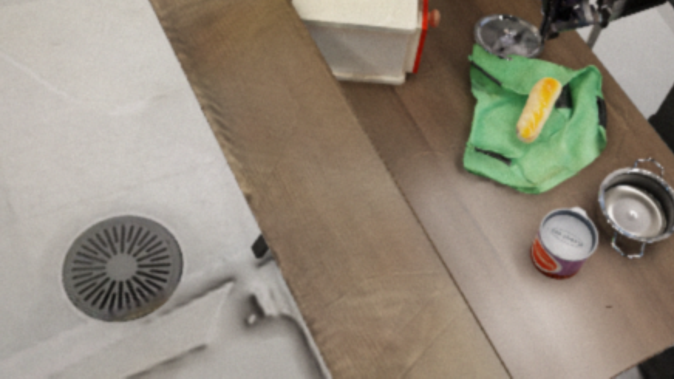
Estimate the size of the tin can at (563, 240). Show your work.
Real span ~ 8.4 cm
Edges: (539, 271), (585, 213)
Span in pixels = sqrt((585 - 539)**2 + (271 - 213)**2) = 74 px
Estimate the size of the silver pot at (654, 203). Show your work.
Real span ~ 9.9 cm
Edges: (619, 170), (655, 242)
Span in pixels = sqrt((655 - 619)**2 + (242 - 170)**2) = 80 px
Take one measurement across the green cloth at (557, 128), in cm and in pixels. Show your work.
Real span ~ 17.1 cm
Edges: (474, 113), (605, 137)
Span in pixels = sqrt((605 - 474)**2 + (137 - 113)**2) = 133 px
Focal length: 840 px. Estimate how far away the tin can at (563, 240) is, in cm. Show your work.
Depth = focal length * real span / span in pixels = 840 * 8.4 / 74 = 95.4 cm
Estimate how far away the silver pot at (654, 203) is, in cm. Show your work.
Depth = focal length * real span / span in pixels = 840 * 9.9 / 80 = 104.0 cm
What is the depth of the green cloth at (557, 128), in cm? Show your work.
Depth = focal length * real span / span in pixels = 840 * 17.1 / 133 = 108.0 cm
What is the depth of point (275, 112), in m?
0.888
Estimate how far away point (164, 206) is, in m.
1.742
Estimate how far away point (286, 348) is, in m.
1.608
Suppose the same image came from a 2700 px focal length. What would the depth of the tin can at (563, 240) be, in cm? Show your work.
Depth = focal length * real span / span in pixels = 2700 * 8.4 / 74 = 306.5 cm
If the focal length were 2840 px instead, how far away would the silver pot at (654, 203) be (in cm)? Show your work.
Depth = focal length * real span / span in pixels = 2840 * 9.9 / 80 = 351.4 cm
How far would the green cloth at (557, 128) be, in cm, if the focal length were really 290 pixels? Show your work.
Depth = focal length * real span / span in pixels = 290 * 17.1 / 133 = 37.3 cm
